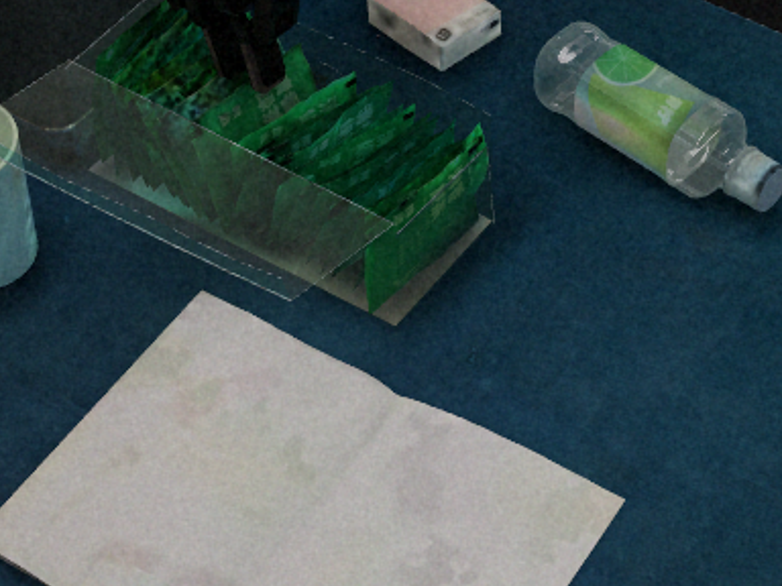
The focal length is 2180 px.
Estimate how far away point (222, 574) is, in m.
1.186
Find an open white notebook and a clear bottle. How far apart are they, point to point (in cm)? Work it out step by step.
Open white notebook: pixel (190, 530), depth ≈ 120.2 cm
Clear bottle: pixel (597, 66), depth ≈ 138.7 cm
Difference in the image plane ≈ 35.5 cm
Depth difference = 138.7 − 120.2 = 18.5 cm
Straight-line distance = √(difference in the image plane² + depth difference²) = √(35.5² + 18.5²) = 40.0 cm
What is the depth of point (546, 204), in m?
1.382
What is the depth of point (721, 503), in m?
1.235
